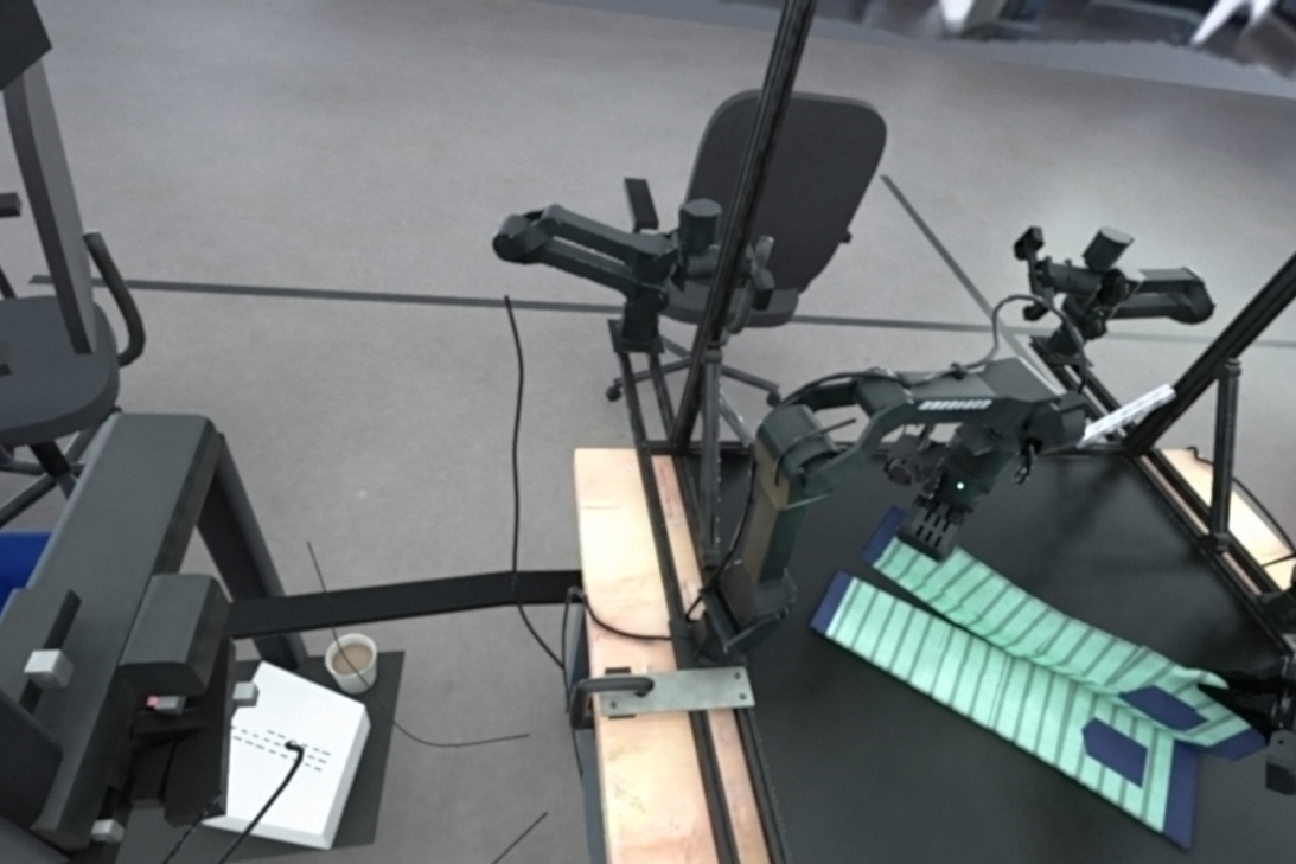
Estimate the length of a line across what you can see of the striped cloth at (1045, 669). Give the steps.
Real size: about 17.4 cm
Edges: (1005, 738), (1075, 620)
Size in pixels = sqrt((1075 - 1005)^2 + (738 - 620)^2) = 137 px
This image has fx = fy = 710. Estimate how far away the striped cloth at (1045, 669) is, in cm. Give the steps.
Depth = focal length * real size / size in pixels = 710 * 17.4 / 137 = 90.2 cm
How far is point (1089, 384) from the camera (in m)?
1.480
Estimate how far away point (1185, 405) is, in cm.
121.9
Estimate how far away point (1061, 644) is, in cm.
90.3
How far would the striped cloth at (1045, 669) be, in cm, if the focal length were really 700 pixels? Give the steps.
Depth = focal length * real size / size in pixels = 700 * 17.4 / 137 = 88.9 cm
